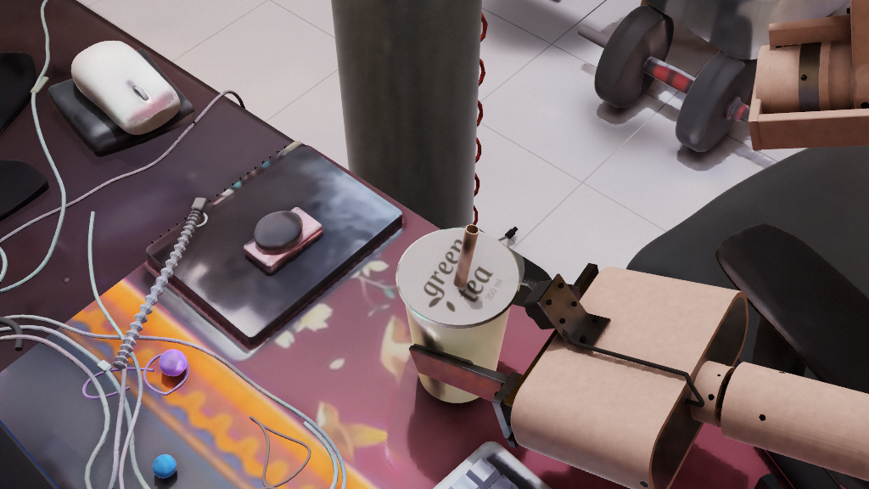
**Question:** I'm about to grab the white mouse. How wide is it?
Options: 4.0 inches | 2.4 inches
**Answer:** 2.4 inches

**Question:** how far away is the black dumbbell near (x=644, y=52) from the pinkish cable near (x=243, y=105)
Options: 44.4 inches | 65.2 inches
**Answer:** 44.4 inches

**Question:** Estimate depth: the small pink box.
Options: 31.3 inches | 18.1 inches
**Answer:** 31.3 inches

